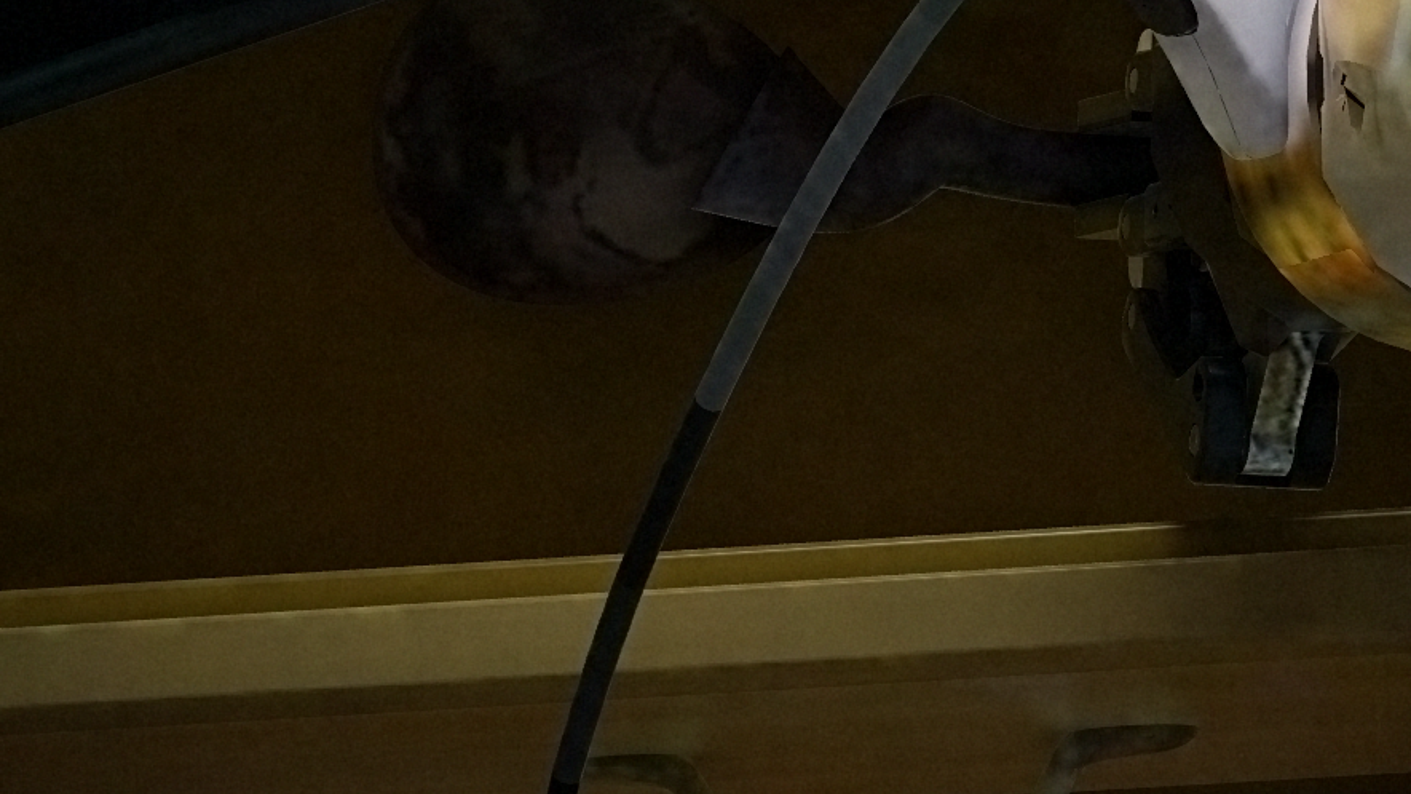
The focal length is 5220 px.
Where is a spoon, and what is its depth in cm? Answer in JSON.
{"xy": [620, 171], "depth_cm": 108.1}
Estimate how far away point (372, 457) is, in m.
1.13
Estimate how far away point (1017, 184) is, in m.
1.07
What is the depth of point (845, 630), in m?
0.98
